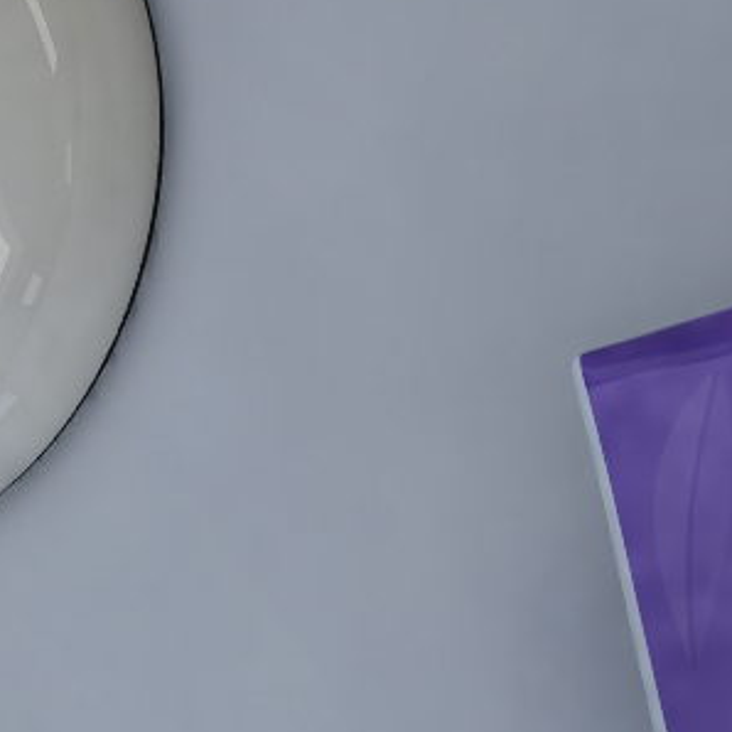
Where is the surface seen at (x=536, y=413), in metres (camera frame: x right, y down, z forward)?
(0.032, 0.009, 0.285)

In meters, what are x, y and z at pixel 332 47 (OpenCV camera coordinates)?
(-0.007, -0.064, 0.312)

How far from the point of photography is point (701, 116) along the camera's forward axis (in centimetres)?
27.2

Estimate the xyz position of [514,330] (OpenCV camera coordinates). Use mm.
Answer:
(28, -7, 288)

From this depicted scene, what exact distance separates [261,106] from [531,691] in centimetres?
13.0

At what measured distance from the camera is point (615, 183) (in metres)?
0.28

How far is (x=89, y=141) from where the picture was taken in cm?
31.9

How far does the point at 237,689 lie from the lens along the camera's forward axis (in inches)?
12.37

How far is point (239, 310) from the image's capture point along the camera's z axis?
1.047ft

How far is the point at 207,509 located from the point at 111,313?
4.6 centimetres

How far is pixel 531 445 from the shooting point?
285 millimetres

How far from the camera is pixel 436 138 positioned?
0.981ft

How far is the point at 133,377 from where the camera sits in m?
0.33

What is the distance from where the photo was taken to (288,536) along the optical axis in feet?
1.02

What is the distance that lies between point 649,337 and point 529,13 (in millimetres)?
100
